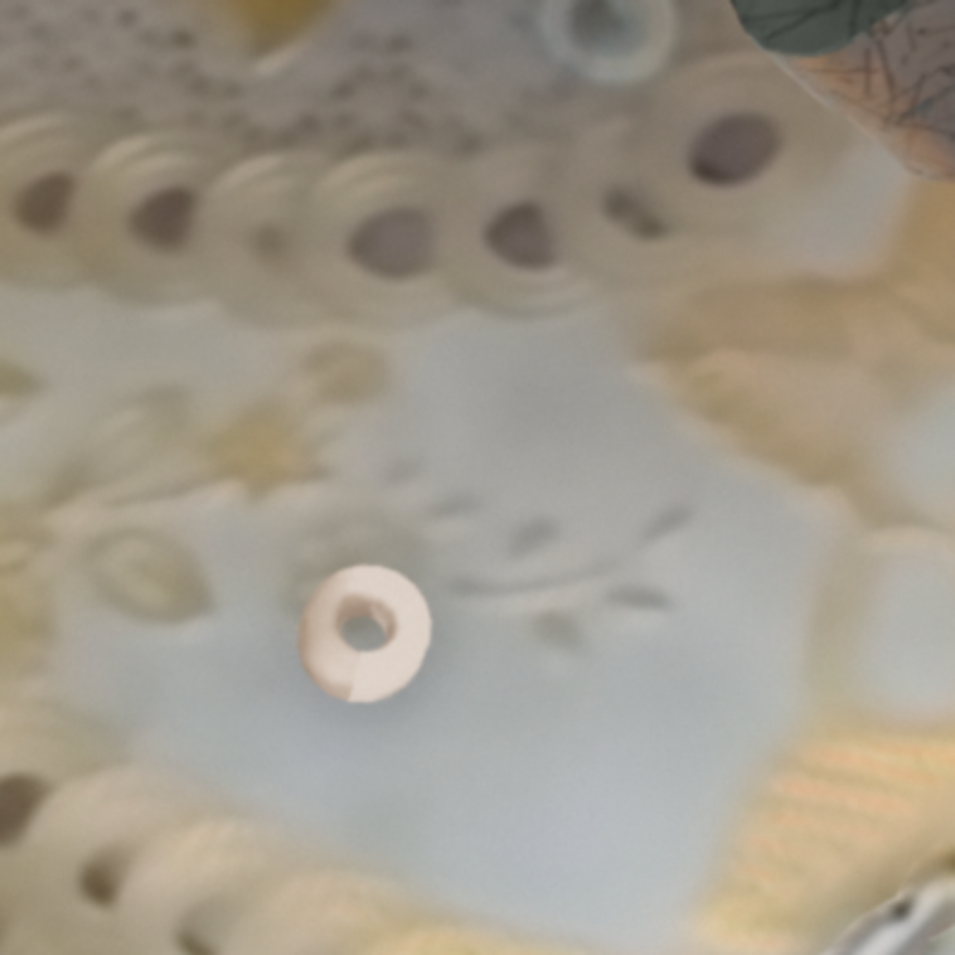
The z-distance from the camera to the pale beige washer at column 316, row 645 is 0.60 metres.
